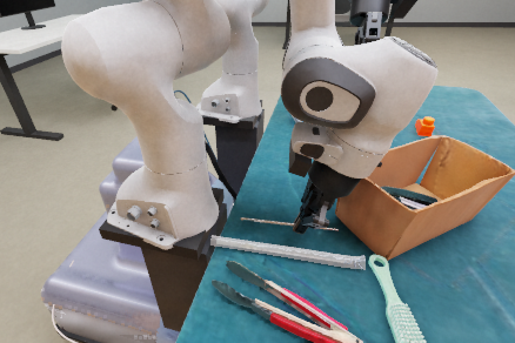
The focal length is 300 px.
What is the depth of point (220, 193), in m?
0.646
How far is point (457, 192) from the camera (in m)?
0.595
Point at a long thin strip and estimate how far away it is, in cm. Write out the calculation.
Position in the image: (216, 242)
Edges: (210, 242), (365, 263)
Size in pixels = √((365 - 210)² + (263 - 242)²) = 156 px
Physical size ≈ 27.0 cm
Depth = focal length × physical size / size in pixels = 300 × 27.0 / 156 = 51.9 cm
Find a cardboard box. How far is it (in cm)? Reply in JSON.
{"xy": [387, 229], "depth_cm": 48.6}
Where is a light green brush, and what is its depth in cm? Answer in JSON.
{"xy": [408, 335], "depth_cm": 39.8}
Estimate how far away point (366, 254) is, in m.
0.529
